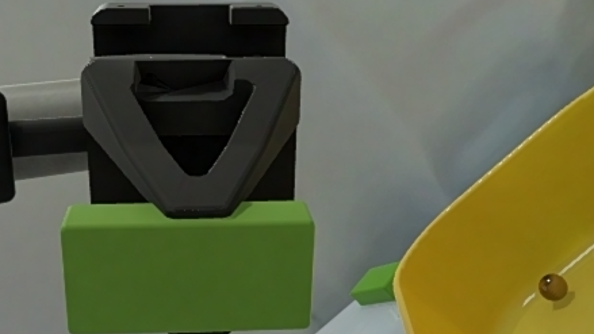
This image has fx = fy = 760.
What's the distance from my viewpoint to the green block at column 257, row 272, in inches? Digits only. 6.9
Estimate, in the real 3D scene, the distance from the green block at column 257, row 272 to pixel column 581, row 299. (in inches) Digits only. 9.2
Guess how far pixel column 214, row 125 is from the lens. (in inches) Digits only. 9.0
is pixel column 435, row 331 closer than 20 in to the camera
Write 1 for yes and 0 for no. 1
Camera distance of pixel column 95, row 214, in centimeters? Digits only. 17.3
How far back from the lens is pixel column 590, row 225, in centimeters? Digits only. 39.3
